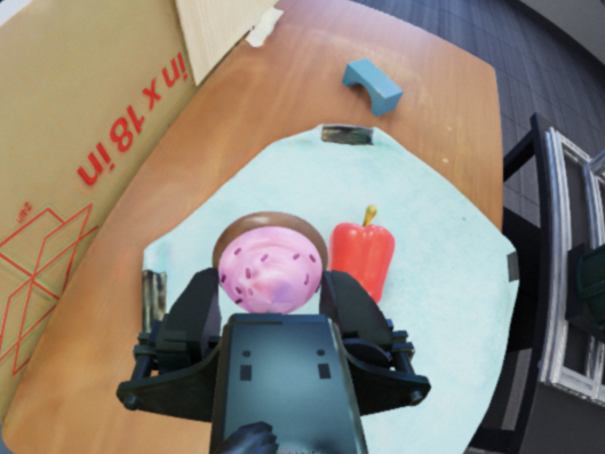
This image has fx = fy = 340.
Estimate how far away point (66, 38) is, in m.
0.165
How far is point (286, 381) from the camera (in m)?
0.061
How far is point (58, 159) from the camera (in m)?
0.202
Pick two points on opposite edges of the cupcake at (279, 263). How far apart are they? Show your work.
Real span ≈ 5.2 cm
Endpoints: (211, 263), (328, 263)
Span in the image = 328 - 211 = 117 px
